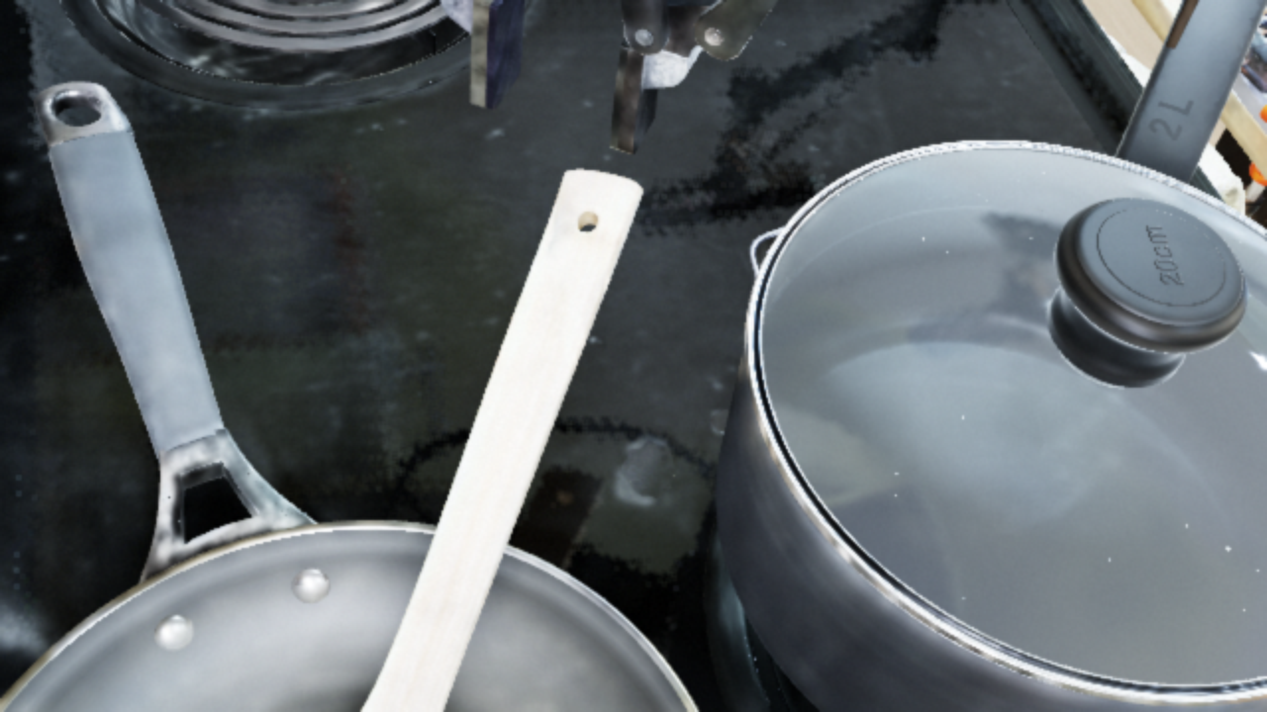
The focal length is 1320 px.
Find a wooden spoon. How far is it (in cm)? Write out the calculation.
Position in the image: (539, 327)
Endpoints: (469, 435), (538, 461)
Apparent size = sqrt((538 - 469)**2 + (461 - 435)**2) = 74 px
Real size ~ 2.3 cm
Distance from the camera = focal length * real size / apparent size = 1320 * 2.3 / 74 = 41.0 cm
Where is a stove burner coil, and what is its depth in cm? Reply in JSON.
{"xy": [396, 18], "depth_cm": 61.7}
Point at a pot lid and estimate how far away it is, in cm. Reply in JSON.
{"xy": [973, 457], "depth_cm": 35.3}
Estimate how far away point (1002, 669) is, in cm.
33.8
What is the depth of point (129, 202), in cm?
43.6
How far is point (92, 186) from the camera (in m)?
0.44
